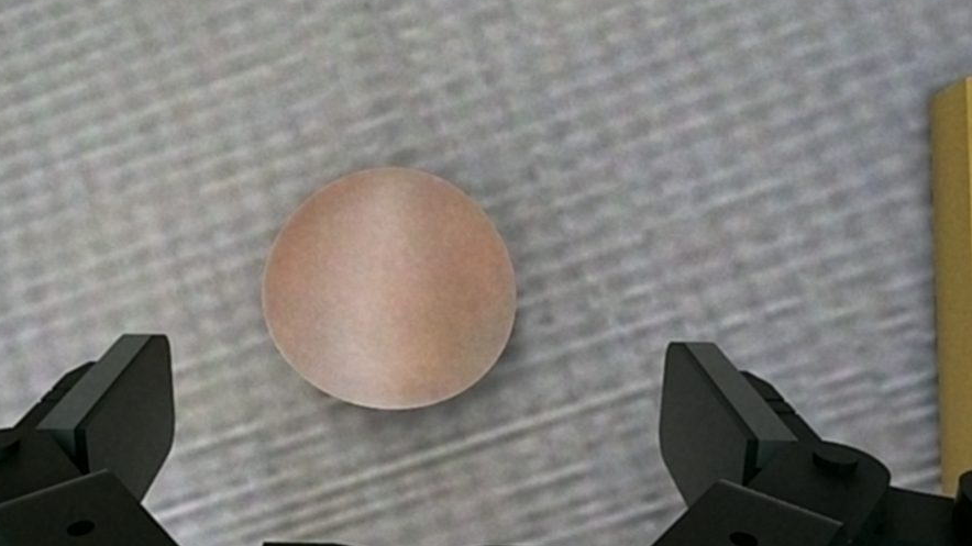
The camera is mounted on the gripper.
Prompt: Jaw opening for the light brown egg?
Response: The light brown egg has a width of 0.060 m.

